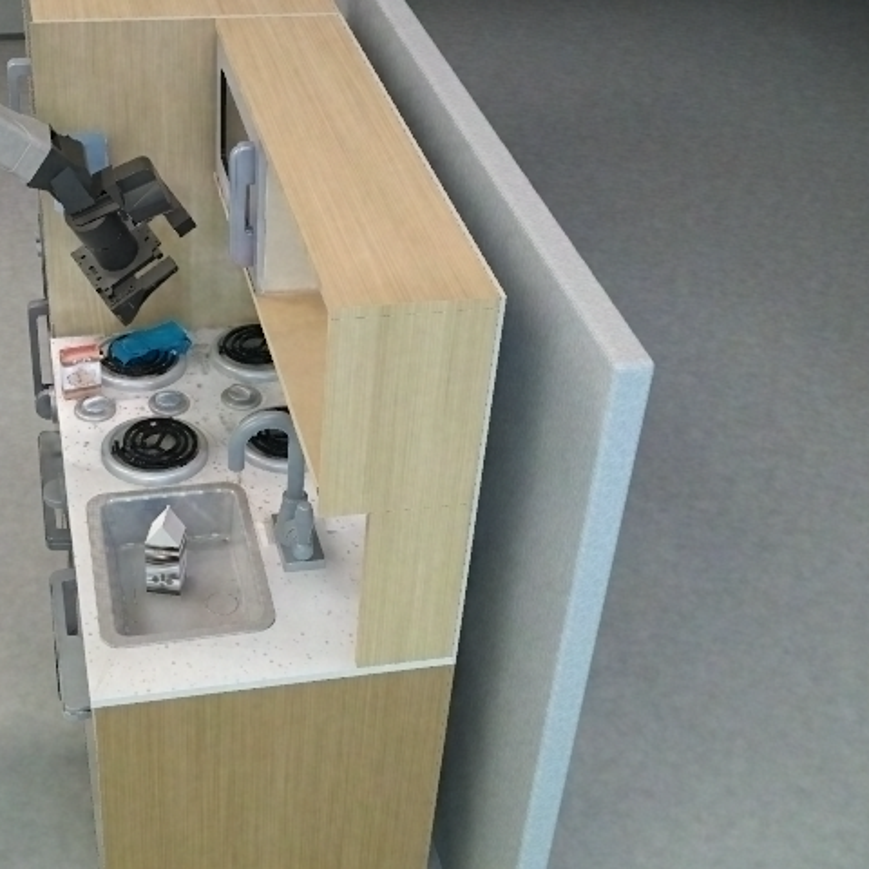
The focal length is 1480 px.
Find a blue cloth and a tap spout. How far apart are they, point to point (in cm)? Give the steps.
Blue cloth: at (127, 352), depth ≈ 195.7 cm
Tap spout: at (294, 460), depth ≈ 164.0 cm
Difference across the image ≈ 27.0 cm
Depth difference = 195.7 − 164.0 = 31.7 cm
Distance = √(difference across the image² + depth difference²) = √(27.0² + 31.7²) = 41.6 cm
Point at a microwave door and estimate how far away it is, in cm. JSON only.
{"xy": [250, 181], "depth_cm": 164.4}
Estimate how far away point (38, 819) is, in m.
2.131
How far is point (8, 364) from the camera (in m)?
3.055
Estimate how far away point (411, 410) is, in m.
1.378
